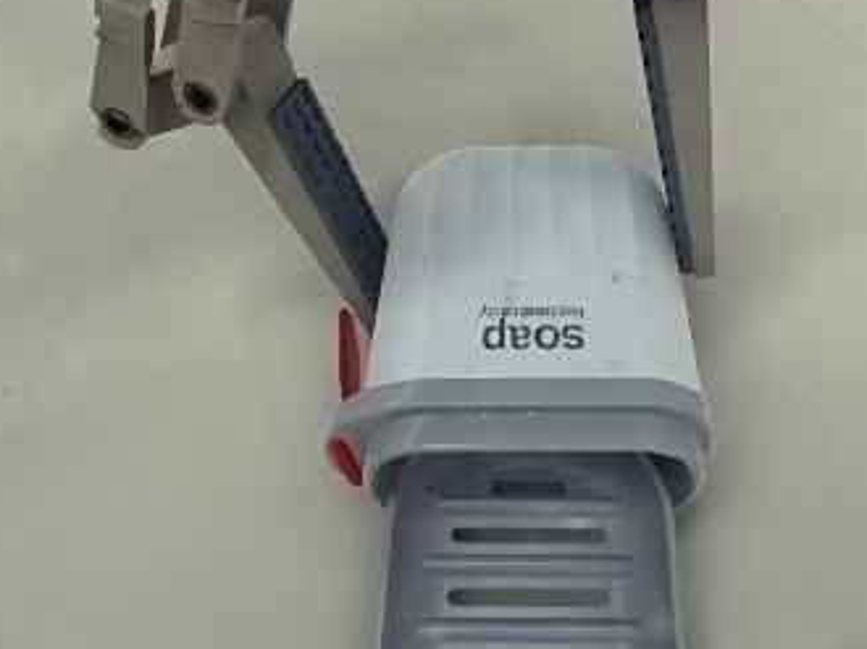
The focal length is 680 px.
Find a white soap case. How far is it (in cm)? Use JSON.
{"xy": [518, 285], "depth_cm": 13.0}
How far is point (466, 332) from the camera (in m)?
0.124
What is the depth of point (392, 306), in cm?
13.2
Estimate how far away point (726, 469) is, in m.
0.157
